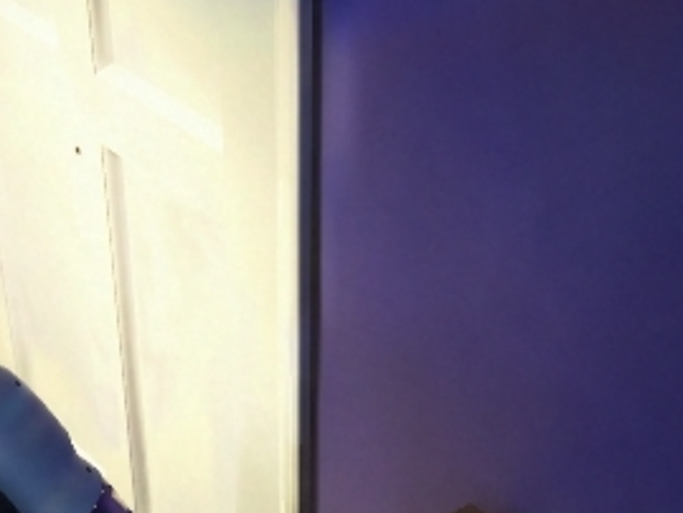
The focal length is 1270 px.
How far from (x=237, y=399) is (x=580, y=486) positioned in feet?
2.033

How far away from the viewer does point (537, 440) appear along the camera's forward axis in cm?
123.8

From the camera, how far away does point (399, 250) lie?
132.6 cm

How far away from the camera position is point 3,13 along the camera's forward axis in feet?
6.258

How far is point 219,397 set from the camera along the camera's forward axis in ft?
5.860

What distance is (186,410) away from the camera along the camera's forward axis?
6.174 feet

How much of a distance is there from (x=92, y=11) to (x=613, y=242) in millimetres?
877

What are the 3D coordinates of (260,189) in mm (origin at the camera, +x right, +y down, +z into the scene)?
(-91, -77, 1496)

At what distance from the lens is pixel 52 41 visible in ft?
5.964

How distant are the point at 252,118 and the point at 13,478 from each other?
674 mm

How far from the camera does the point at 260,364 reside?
1.624m

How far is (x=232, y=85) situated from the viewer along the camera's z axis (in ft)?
4.842

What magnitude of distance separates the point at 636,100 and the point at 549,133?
10.7 centimetres

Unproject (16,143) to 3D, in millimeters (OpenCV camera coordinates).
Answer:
(-495, -171, 2057)

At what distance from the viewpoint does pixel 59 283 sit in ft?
6.891

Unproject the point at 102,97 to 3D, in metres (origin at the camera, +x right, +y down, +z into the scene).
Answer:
(-0.308, -0.206, 1.736)
